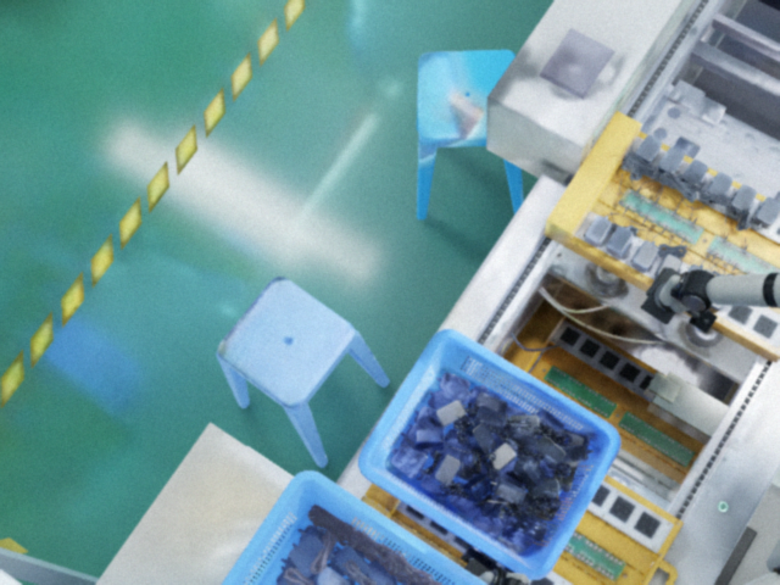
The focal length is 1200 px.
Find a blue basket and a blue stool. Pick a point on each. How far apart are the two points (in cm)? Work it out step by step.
Blue basket: pixel (452, 405), depth ≈ 237.7 cm
Blue stool: pixel (283, 367), depth ≈ 284.7 cm
Difference across the image ≈ 37.9 cm
Depth difference = 284.7 - 237.7 = 47.0 cm
Total distance = √(difference across the image² + depth difference²) = √(37.9² + 47.0²) = 60.4 cm
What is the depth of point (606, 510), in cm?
239.8
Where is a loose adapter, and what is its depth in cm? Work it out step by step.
Pixel: (447, 469)
Edges: (437, 484), (455, 457)
Span in the image = √((455 - 437)² + (484 - 457)²) = 32 px
True span ≈ 6.4 cm
Distance from the camera = focal length × true span / span in the image = 1200 × 6.4 / 32 = 240.0 cm
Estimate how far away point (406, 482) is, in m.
2.404
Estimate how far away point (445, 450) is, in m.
2.359
